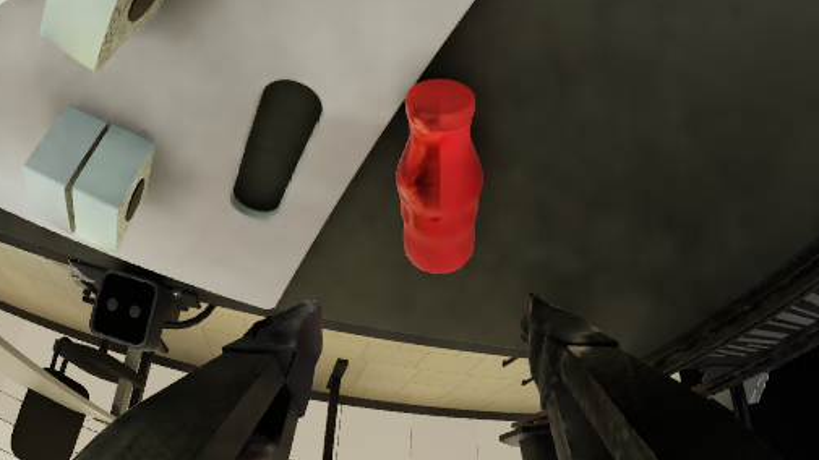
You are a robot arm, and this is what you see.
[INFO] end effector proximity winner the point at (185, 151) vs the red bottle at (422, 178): the red bottle at (422, 178)
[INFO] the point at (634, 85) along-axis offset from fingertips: 5.4 cm
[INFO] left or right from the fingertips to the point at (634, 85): right
